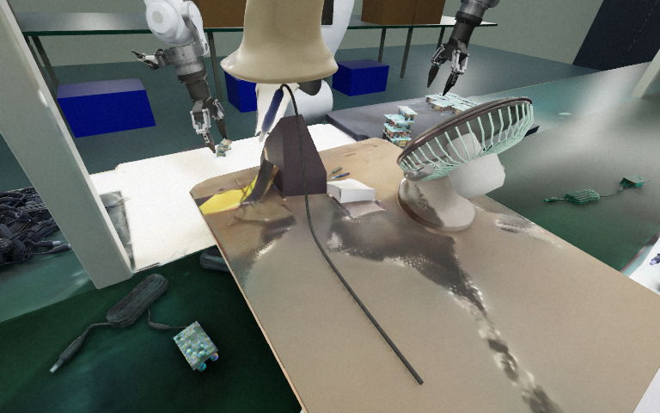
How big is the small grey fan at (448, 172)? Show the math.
Real size: about 22.4 cm
Opposite edges: (411, 218), (510, 97)
Size in pixels = sqrt((510 - 411)^2 + (218 - 97)^2) = 156 px
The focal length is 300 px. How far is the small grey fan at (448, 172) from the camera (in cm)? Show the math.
Distance = focal length * real size / size in pixels = 300 * 22.4 / 156 = 43.1 cm
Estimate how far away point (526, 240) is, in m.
0.49
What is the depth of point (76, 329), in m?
0.42
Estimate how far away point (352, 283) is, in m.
0.40
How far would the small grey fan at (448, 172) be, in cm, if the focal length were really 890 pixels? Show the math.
Distance = focal length * real size / size in pixels = 890 * 22.4 / 156 = 127.8 cm
